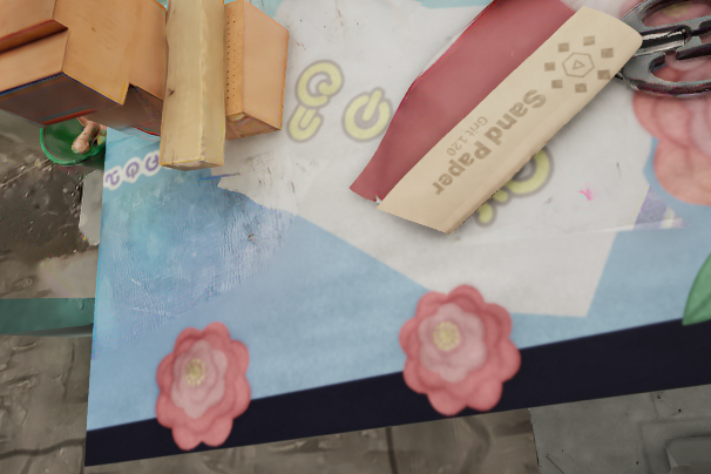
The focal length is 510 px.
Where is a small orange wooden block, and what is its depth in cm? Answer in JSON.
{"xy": [246, 87], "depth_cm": 43.8}
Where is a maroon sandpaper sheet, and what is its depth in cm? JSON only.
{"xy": [453, 102], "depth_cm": 41.3}
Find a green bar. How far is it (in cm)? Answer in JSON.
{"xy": [18, 319], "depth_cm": 132.0}
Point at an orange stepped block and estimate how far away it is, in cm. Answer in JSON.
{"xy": [99, 54], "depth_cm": 37.9}
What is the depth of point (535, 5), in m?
0.405
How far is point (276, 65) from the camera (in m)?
0.479
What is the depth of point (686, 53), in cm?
35.6
